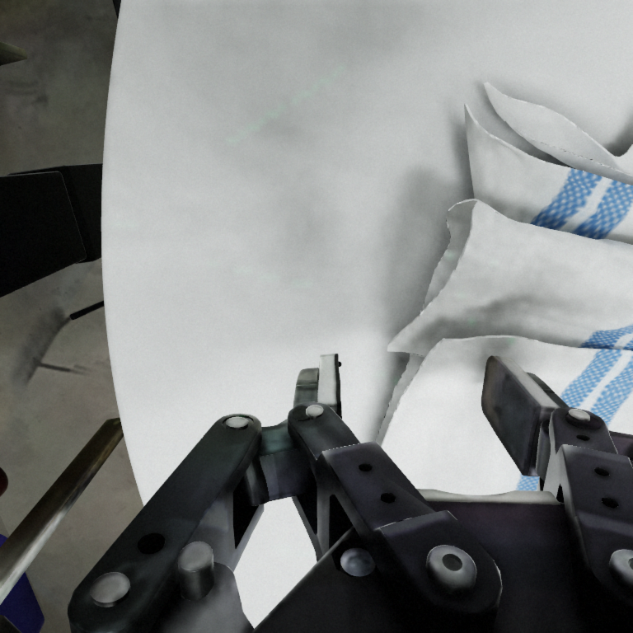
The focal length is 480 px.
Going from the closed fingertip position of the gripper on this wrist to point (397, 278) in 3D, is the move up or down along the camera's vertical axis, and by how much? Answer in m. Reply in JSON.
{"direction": "up", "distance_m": 0.037}

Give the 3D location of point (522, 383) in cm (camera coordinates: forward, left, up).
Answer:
(13.7, -5.9, -1.9)

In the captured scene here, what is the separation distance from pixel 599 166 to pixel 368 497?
0.492 feet

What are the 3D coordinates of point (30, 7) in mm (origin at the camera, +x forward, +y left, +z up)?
(775, 463, 501)

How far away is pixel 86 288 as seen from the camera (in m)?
0.926

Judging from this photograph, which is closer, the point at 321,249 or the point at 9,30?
the point at 321,249

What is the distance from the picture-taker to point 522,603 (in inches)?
2.78

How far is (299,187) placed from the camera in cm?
18.3

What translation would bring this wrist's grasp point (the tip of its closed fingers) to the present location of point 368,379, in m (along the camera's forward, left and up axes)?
(0.041, 0.009, -0.006)

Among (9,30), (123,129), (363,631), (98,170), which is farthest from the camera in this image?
(9,30)

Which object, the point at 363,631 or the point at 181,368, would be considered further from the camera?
the point at 181,368

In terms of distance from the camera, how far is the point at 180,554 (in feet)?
0.253

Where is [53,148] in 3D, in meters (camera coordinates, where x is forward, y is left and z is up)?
(0.845, 0.465, 0.296)

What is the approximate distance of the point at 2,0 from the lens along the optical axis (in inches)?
30.42

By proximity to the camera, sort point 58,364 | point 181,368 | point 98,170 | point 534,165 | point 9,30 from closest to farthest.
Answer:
point 534,165 → point 181,368 → point 98,170 → point 9,30 → point 58,364

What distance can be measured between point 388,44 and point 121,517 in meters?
1.184

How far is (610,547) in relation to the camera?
70 millimetres

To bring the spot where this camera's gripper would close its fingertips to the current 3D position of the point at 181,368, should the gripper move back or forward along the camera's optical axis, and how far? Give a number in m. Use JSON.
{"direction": "forward", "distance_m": 0.041}

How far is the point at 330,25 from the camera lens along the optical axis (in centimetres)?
16.6

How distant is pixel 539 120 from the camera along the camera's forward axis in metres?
0.166

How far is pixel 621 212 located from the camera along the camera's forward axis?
0.157m

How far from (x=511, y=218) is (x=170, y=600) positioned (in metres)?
0.155

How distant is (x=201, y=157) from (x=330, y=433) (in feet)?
0.396

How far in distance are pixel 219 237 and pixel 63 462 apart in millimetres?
1068

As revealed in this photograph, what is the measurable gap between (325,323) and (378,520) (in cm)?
12.7

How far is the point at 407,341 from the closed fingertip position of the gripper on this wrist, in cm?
1.7

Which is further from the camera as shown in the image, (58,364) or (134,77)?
(58,364)
